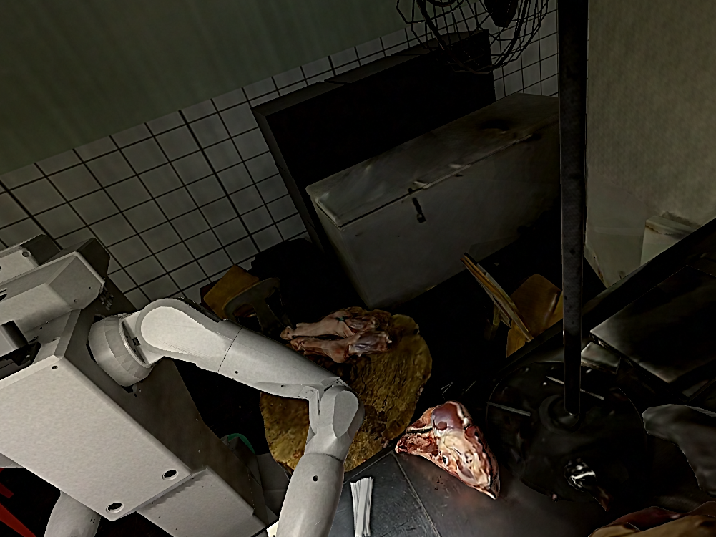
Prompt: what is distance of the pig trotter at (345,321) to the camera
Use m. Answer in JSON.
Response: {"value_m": 1.46}

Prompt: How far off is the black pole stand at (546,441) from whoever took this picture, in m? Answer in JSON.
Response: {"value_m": 0.91}

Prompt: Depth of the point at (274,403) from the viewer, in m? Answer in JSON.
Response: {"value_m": 1.36}

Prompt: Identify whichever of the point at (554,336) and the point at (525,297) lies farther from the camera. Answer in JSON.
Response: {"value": "point at (525,297)"}

